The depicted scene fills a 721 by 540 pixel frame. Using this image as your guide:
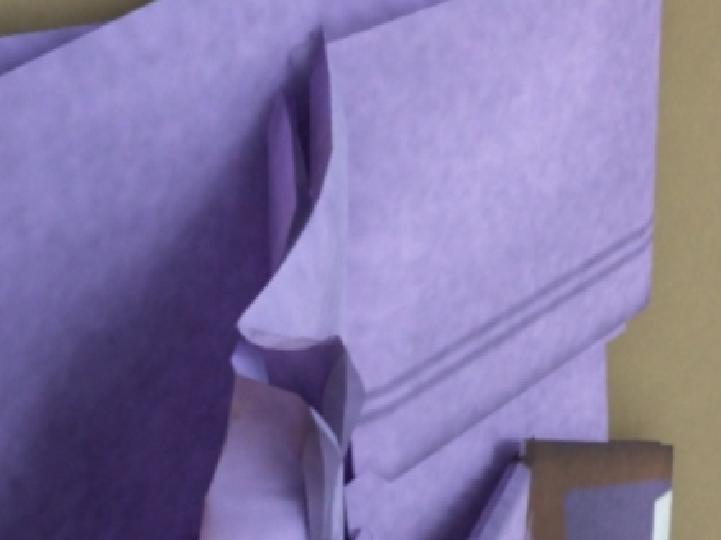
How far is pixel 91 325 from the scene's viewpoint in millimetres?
174

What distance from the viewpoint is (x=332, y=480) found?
0.127 m

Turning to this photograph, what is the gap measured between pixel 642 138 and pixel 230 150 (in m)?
0.104

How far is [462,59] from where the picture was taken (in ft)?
0.715

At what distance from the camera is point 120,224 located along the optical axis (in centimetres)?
17.5

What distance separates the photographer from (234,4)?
0.186 m

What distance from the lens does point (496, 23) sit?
22.3cm

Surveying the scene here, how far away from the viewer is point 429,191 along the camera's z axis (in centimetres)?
21.9

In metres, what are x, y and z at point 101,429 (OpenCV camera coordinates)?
(-0.034, 0.021, 0.181)

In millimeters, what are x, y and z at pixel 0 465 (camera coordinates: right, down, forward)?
(-43, 23, 165)

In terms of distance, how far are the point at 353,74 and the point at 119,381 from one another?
0.056 m

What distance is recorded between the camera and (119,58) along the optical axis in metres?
0.169

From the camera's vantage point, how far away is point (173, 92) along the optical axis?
17.8 centimetres

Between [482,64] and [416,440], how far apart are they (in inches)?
2.46

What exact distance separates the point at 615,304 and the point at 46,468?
13.6 centimetres

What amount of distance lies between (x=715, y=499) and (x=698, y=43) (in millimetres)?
133

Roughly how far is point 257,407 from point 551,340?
5.34 inches

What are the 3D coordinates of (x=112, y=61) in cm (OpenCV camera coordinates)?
(-3.0, -2.5, 16.8)
